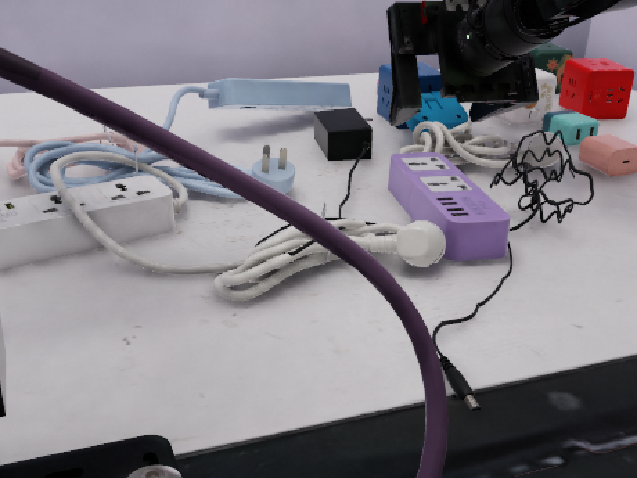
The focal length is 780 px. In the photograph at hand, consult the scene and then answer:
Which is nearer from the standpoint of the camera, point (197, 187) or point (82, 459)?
point (82, 459)

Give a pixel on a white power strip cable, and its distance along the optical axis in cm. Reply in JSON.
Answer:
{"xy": [60, 189], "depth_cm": 55.9}

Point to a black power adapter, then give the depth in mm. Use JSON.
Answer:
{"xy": [348, 136], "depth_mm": 751}

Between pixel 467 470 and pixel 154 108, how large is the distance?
25.80 inches

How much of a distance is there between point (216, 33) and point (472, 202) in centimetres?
57.5

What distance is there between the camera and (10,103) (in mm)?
909

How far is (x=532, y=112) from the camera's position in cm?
87.9

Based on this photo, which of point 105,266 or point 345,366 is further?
point 105,266

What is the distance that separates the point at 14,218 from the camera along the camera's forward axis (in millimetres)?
542

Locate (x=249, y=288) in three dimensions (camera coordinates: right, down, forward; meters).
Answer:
(-0.045, 0.032, 0.505)

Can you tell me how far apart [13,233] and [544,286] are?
0.368m

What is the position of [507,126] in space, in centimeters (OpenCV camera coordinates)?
(21.6, -12.8, 88.5)

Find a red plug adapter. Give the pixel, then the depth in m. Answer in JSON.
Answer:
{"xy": [605, 78], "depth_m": 0.897}

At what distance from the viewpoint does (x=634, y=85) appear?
1.168 metres

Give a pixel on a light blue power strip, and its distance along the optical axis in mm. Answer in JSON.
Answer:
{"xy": [258, 89], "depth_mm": 801}

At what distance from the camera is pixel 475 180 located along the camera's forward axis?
724 mm

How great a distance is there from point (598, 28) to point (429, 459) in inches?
44.61

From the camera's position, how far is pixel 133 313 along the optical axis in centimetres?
49.1

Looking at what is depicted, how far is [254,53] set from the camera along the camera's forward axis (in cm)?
107.0

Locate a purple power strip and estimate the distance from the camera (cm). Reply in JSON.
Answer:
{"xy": [461, 222], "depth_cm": 55.1}

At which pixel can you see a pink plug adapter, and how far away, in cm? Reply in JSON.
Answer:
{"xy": [621, 151], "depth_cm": 73.4}

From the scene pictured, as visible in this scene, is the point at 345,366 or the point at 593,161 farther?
the point at 593,161

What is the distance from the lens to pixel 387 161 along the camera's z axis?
2.511 feet
